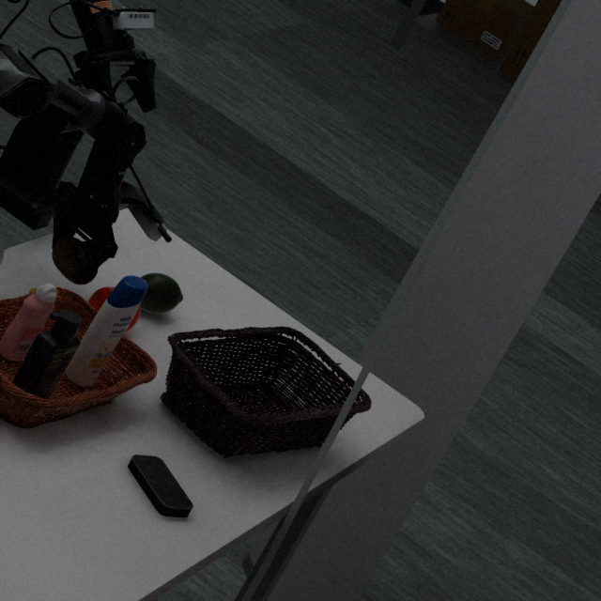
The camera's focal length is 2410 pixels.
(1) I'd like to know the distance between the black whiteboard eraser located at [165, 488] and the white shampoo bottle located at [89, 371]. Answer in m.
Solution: About 0.22 metres.
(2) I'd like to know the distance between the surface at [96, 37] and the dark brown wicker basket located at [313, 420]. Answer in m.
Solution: About 0.66 metres.
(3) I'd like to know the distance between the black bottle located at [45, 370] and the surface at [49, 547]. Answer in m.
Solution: About 0.30 metres.
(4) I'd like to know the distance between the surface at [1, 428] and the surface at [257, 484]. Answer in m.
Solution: About 0.40 metres.
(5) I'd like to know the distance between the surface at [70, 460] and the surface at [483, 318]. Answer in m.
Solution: About 1.15 metres.
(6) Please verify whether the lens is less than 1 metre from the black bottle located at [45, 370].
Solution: No.
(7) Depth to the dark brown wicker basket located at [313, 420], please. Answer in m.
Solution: About 3.42 metres.
